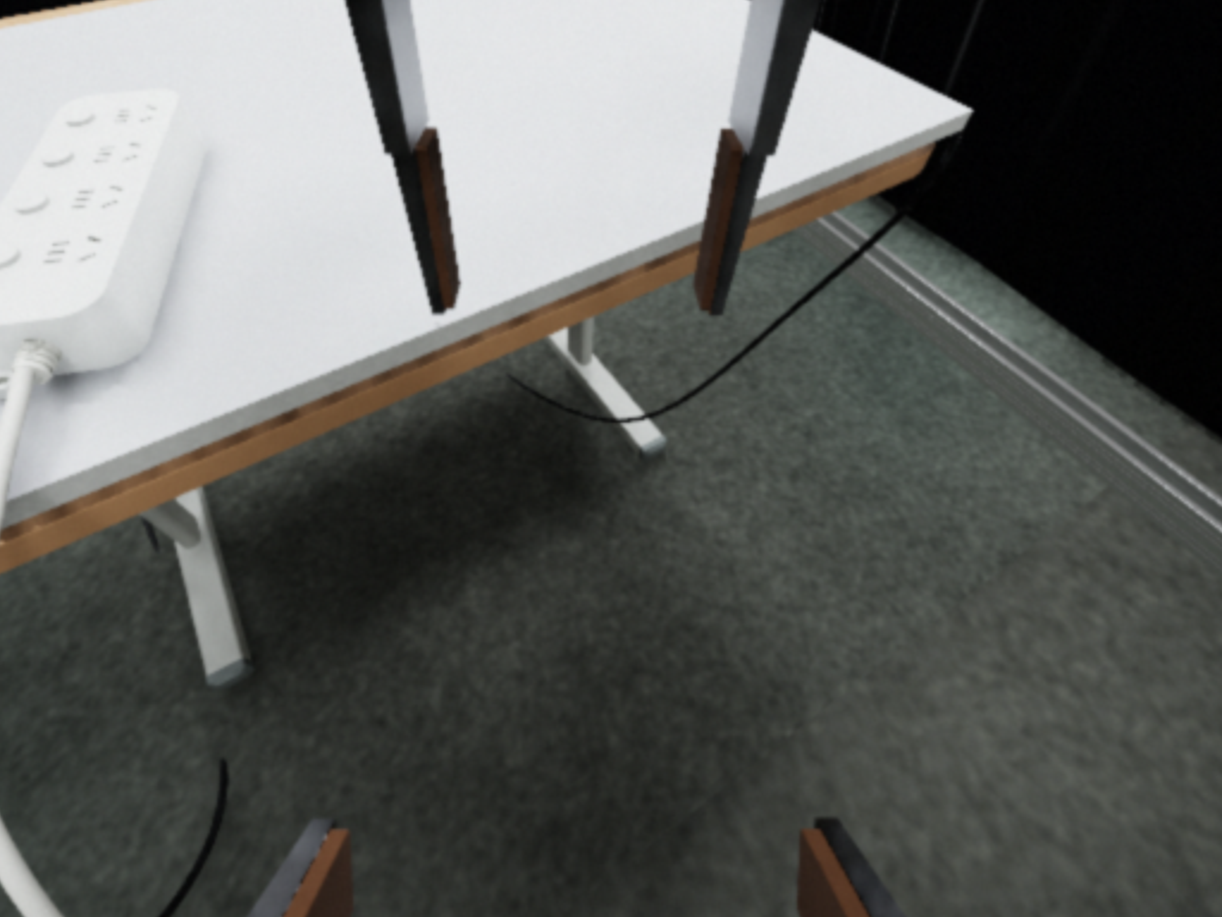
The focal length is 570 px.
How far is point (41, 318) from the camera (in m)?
0.23
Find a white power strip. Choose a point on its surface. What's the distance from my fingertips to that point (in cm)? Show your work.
Where the fingertips would meet: pixel (575, 865), depth ≈ 9.5 cm
White power strip: pixel (75, 206), depth ≈ 28.0 cm
Forward = object depth − fingertip depth = 28.0 − 9.5 = 18.5 cm
Right of the fingertips ≈ -24.4 cm
Down from the fingertips ≈ -18.7 cm
Straight-line distance = √(forward² + right² + down²) = √(18.5² + (-24.4)² + (-18.7)²) = 35.9 cm
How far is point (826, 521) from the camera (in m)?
0.93
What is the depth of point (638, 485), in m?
0.97
